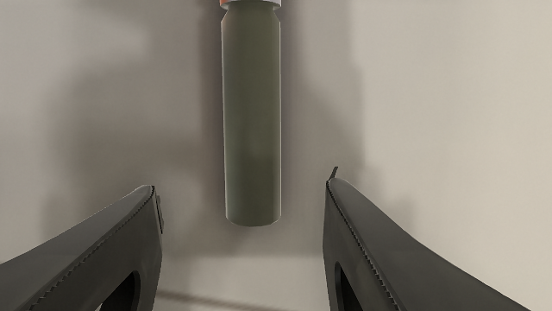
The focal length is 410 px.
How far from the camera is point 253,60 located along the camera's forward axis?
9.7cm

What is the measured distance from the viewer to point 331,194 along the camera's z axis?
0.080 metres

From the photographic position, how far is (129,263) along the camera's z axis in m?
0.072

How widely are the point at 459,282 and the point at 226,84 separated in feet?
0.231

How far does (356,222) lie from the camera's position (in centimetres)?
6.5

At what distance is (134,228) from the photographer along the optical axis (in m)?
0.074

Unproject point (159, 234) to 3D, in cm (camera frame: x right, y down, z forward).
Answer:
(-2.6, 1.7, 9.2)

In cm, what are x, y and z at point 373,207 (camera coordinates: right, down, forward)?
(1.7, 0.9, 7.1)

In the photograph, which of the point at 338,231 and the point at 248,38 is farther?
the point at 248,38

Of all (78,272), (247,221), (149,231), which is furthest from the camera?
(247,221)

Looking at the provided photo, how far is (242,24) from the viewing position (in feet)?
0.315

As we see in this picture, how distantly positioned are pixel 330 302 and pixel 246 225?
0.030 metres

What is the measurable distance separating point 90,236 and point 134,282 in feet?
0.063

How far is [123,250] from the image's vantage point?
6.9 centimetres

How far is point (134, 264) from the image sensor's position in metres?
0.074

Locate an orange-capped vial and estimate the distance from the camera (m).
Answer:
(255, 50), 0.097 m

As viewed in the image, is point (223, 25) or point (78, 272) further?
point (223, 25)
